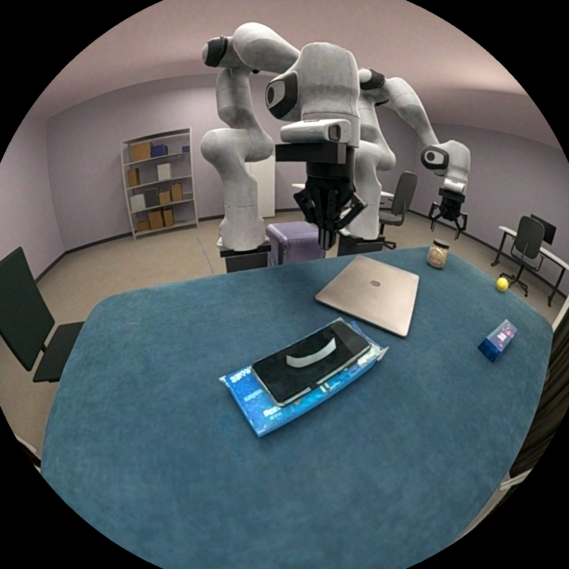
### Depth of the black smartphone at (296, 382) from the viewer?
238 mm

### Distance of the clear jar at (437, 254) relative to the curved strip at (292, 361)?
659 mm

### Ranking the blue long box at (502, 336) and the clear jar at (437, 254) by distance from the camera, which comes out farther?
The clear jar

